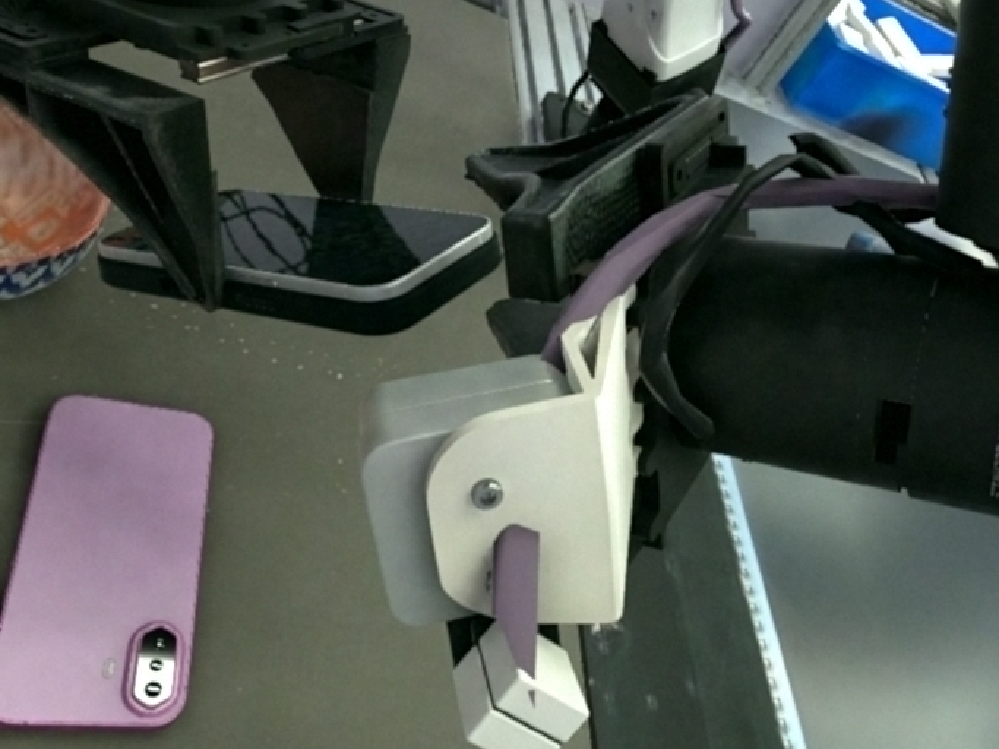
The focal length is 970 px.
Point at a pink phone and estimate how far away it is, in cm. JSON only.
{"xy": [108, 656], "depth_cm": 37.9}
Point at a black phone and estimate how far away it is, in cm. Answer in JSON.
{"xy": [285, 228], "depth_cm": 36.9}
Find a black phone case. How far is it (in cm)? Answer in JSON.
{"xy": [350, 315], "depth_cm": 31.1}
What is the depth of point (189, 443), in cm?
45.5
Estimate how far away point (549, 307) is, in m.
0.341
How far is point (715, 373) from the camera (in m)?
0.227
